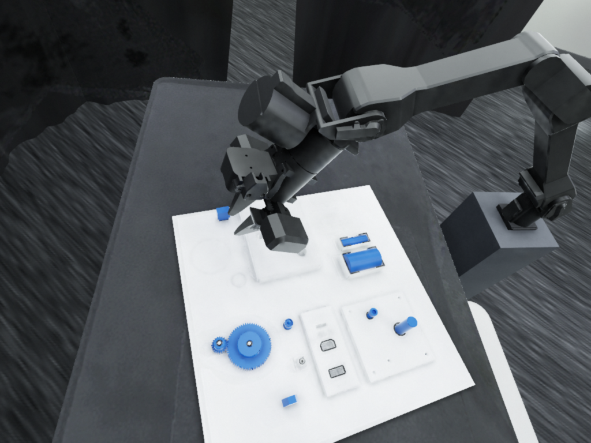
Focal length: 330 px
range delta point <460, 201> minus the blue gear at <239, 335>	4 ft
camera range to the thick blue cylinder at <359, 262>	2 ft
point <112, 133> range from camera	5 ft
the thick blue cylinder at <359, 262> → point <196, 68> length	5 ft
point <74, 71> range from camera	5 ft
